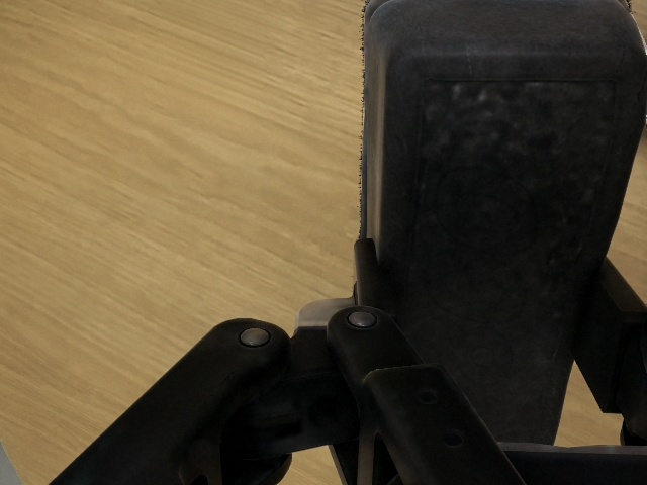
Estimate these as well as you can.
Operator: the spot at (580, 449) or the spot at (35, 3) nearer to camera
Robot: the spot at (580, 449)
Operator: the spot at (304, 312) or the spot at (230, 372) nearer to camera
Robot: the spot at (230, 372)
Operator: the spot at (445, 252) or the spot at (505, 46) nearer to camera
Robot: the spot at (505, 46)
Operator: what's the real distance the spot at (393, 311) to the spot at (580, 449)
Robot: approx. 4.4 cm
